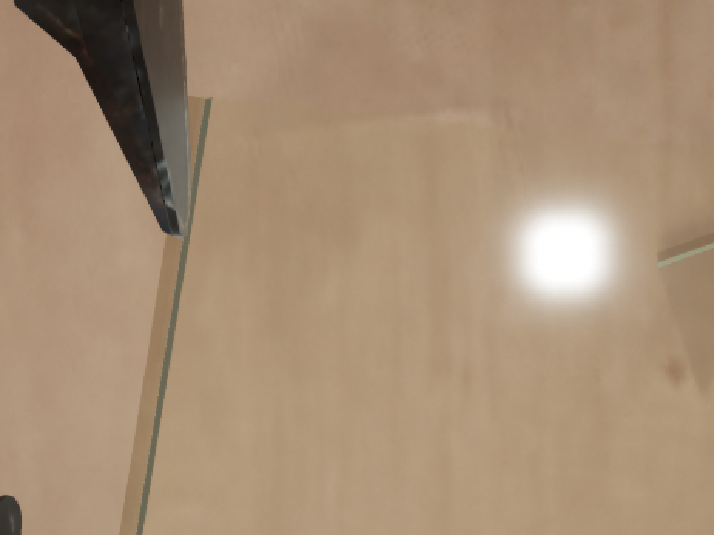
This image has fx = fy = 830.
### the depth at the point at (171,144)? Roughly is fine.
Approximately 11 centimetres

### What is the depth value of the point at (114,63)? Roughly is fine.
Approximately 9 centimetres

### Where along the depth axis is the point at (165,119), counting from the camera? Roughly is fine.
Approximately 10 centimetres

